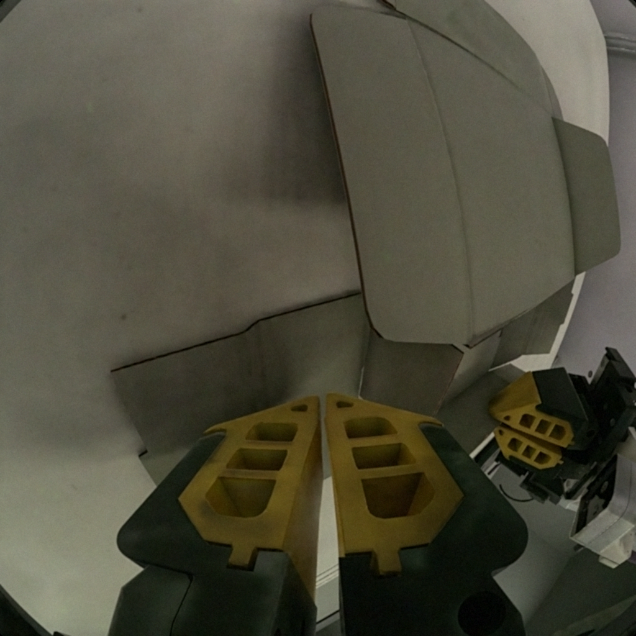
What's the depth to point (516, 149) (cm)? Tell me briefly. Along the camera's viewing axis, point (516, 149) is 9.0 cm out.
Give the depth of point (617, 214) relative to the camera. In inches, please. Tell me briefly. In this image, the depth of point (617, 214) is roughly 4.6 in.
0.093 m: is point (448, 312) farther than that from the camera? No.
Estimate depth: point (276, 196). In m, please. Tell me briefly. Seen from the camera, point (276, 196) lies at a depth of 0.072 m.
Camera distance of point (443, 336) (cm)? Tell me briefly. The estimated depth of point (443, 336) from the camera is 6.9 cm.
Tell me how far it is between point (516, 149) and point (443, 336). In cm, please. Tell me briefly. Going straight from point (516, 149) to point (443, 336) covers 8.7 cm.
